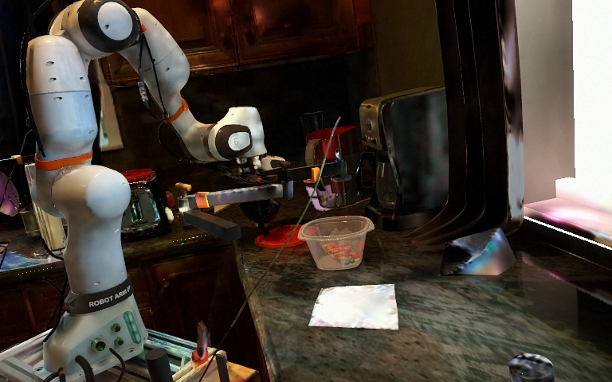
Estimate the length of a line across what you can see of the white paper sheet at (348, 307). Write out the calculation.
Actual size ≈ 15.6 cm
Edges: (313, 307), (396, 307)
Size in the image = 396 - 313 = 83 px
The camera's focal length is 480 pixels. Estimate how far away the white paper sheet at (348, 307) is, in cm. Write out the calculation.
Distance = focal length × actual size / size in the image = 480 × 15.6 / 83 = 90.2 cm
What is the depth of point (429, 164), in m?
1.264
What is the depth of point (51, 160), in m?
0.930
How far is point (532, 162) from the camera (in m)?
1.112
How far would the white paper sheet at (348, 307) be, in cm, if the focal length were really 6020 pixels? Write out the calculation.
Distance = focal length × actual size / size in the image = 6020 × 15.6 / 83 = 1131.5 cm
